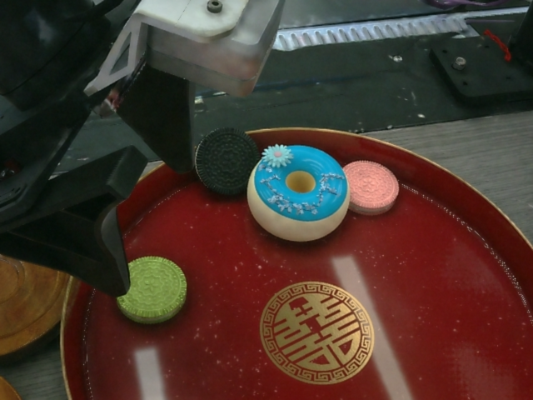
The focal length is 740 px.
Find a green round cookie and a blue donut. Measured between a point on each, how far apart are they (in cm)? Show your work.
Green round cookie: at (161, 277), depth ≈ 45.5 cm
Blue donut: at (288, 167), depth ≈ 49.3 cm
Gap across the image ≈ 10.6 cm
Depth gap = 49.3 - 45.5 = 3.8 cm
Straight-line distance = √(gap across the image² + depth gap²) = √(10.6² + 3.8²) = 11.3 cm
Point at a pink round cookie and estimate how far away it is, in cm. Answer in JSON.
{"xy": [361, 175], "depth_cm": 52.3}
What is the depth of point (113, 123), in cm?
55.0
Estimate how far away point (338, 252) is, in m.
0.49
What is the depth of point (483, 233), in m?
0.51
